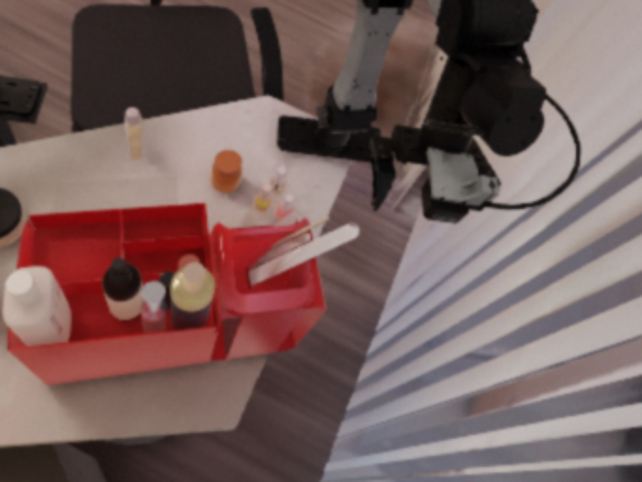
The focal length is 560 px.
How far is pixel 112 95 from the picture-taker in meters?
1.322

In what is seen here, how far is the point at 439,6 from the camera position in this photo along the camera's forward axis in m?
0.552

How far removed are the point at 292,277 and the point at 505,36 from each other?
1.275 ft

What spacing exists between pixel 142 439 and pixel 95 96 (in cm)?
85.1

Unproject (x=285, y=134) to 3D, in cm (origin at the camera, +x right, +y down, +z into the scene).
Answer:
(-6.8, -20.3, 102.1)

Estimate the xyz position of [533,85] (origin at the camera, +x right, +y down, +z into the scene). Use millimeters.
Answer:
(191, -143, 495)

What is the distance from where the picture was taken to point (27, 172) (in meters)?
0.909

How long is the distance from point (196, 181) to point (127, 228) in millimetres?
224

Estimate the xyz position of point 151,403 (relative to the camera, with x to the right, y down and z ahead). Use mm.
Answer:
(-239, 219, 831)

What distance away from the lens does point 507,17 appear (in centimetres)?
51.0

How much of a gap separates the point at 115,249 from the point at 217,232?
0.546ft

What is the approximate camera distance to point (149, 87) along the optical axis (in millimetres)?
1353

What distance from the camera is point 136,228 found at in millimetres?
774

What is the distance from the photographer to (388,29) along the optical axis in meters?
0.774

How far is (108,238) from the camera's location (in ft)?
2.494

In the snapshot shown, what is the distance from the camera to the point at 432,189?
0.571 metres

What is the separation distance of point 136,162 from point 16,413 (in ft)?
1.340
